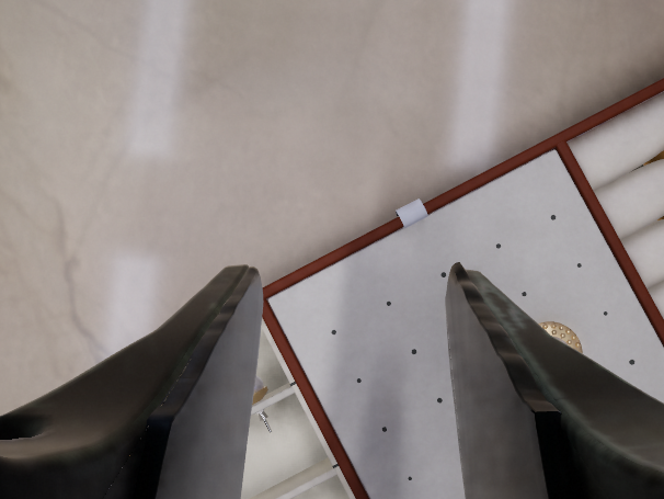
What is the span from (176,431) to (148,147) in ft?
0.561

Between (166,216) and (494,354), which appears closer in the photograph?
(494,354)

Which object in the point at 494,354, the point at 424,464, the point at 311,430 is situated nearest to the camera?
the point at 494,354

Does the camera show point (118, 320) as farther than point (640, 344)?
Yes

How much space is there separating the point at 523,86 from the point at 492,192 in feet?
0.148

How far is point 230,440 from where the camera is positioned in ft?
0.392

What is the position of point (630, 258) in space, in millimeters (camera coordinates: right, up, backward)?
(79, -2, -215)

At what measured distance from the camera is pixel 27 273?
0.242m

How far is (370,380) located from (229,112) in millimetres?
91

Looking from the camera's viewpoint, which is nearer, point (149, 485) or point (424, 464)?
point (149, 485)

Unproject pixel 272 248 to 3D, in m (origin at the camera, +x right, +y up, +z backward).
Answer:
(-0.018, 0.000, -0.240)

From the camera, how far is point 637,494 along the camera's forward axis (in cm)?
6.3

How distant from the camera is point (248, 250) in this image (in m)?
0.241

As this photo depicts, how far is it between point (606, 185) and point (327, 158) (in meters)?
0.080

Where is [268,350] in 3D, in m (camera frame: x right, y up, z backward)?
(-0.018, -0.029, -0.235)

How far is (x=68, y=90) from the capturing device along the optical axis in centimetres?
24.5

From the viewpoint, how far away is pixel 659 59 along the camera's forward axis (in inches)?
9.46

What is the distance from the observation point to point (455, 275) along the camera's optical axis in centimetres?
14.0

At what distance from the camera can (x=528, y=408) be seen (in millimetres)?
87

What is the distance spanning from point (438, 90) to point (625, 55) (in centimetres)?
5.6

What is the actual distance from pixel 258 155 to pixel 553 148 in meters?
0.085

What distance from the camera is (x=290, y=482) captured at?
225mm

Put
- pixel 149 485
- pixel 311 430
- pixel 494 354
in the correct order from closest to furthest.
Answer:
pixel 149 485 < pixel 494 354 < pixel 311 430
